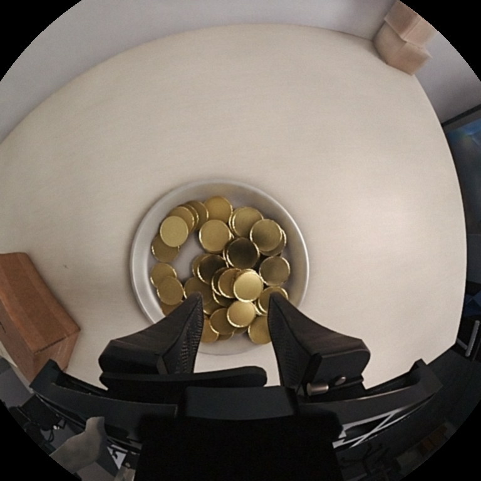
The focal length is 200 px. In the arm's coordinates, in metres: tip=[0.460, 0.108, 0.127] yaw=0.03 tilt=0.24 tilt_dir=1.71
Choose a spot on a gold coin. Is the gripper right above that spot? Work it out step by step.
Gold coin: pixel (242, 259)
Going straight down, the gripper lands at: (237, 273)
Gap right in the picture ≈ 0.004 m
Gap up in the picture ≈ 0.015 m
Picture right, in the arm's axes = (cos(yaw), sin(yaw)) = (cos(0.03), sin(0.03)) = (1.000, 0.030)
Picture up, in the arm's axes = (-sin(yaw), cos(yaw)) = (-0.030, 1.000)
Move = gap right × picture right + gap up × picture up = 0.004 × (1.000, 0.030) + 0.015 × (-0.030, 1.000) = (0.004, 0.015) m
Target = tip + move = (0.460, 0.108) + (0.004, 0.015) = (0.464, 0.123) m
Distance to move = √(0.004² + 0.015²) = 0.016 m
Lined up (within 0.02 m)? 0.016 < 0.02, so yes
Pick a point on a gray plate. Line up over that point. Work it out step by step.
Gray plate: pixel (144, 286)
Going straight down, the gripper lands at: (237, 273)
Gap right in the picture ≈ -0.111 m
Gap up in the picture ≈ -0.022 m
Picture right, in the arm's axes = (cos(yaw), sin(yaw)) = (cos(0.03), sin(0.03)) = (1.000, 0.030)
Picture up, in the arm's axes = (-sin(yaw), cos(yaw)) = (-0.030, 1.000)
Move = gap right × picture right + gap up × picture up = -0.111 × (1.000, 0.030) + (-0.022) × (-0.030, 1.000) = (-0.110, -0.025) m
Target = tip + move = (0.460, 0.108) + (-0.110, -0.025) = (0.350, 0.083) m
Distance to move = √((-0.110)² + (-0.025)²) = 0.113 m
Lined up before the move (within 0.02 m)? 0.113 ≥ 0.02, so no
